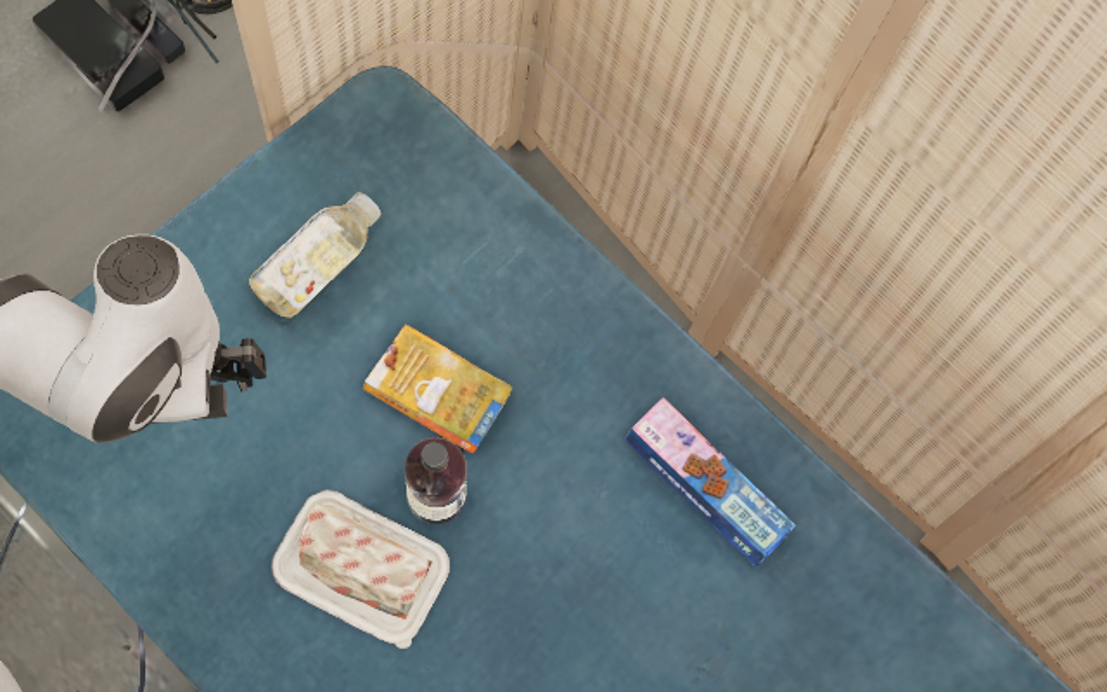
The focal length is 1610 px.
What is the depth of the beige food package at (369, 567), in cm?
181.7
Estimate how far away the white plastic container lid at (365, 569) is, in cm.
185.0
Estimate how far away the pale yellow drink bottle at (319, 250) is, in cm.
191.3
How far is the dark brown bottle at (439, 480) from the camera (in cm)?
171.9
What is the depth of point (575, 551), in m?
1.866
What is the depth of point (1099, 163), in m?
1.605
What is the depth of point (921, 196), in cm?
189.5
